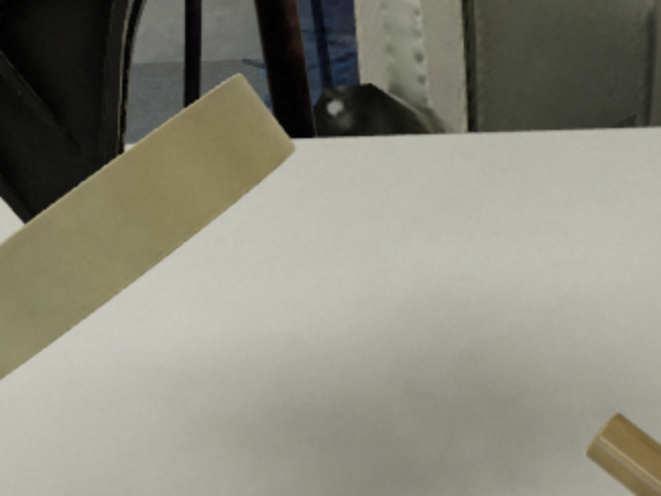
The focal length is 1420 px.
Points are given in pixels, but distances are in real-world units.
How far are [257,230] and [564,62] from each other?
0.80 m

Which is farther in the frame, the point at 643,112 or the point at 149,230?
the point at 643,112

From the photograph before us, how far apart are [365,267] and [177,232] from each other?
23.4 cm

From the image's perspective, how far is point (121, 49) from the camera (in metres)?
0.39

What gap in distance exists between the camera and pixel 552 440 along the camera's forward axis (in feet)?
1.49

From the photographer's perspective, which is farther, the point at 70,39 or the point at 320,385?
the point at 320,385

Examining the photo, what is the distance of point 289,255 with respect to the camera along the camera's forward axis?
1.819 ft

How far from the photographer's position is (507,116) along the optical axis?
1.30 m

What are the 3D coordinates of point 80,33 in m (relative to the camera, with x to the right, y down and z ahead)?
(-0.069, -0.059, 0.390)

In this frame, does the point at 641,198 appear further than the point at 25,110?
Yes

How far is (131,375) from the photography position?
19.75 inches

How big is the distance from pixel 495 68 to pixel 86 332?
0.79 m

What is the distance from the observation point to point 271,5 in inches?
35.88

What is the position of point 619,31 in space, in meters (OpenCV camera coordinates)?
(0.274, -0.205, 1.344)

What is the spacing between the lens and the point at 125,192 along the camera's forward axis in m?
0.31

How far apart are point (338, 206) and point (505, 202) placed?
0.07 m

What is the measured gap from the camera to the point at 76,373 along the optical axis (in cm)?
50.5
